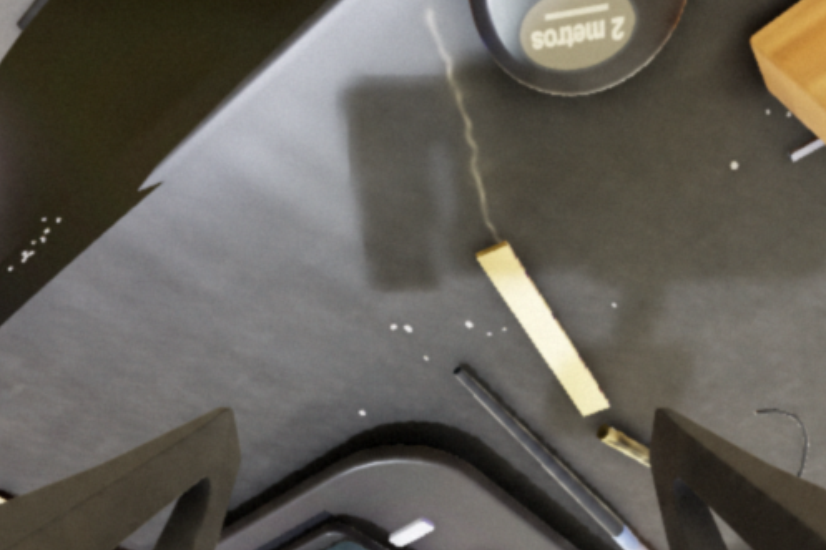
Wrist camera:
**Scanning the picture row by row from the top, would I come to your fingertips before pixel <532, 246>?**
no

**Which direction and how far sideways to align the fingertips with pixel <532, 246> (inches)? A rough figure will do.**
right: 1 in

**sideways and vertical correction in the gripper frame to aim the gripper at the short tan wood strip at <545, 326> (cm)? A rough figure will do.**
right: 3 cm and down: 2 cm

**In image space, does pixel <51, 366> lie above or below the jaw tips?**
above

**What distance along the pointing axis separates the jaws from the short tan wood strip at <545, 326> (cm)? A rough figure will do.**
around 8 cm

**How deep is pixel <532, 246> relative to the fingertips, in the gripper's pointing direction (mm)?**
around 76 mm

